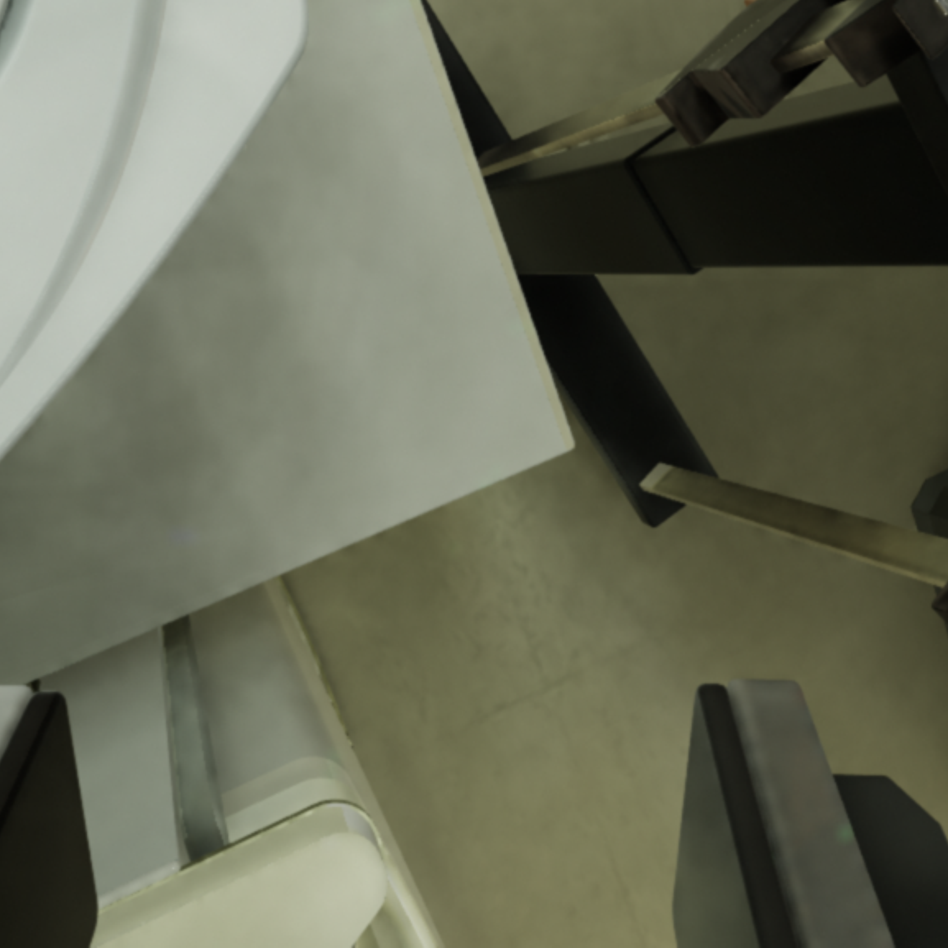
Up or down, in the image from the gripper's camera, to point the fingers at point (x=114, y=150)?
Up
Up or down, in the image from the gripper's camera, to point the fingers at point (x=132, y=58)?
Up
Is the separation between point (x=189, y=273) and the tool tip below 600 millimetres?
Yes
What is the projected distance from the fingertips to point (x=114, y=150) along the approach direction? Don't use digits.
Seventy-one millimetres
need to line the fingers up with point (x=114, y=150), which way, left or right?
Left
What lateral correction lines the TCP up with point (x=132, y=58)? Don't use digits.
Thirty-two millimetres left
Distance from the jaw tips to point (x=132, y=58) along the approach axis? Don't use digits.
Seventy-four millimetres
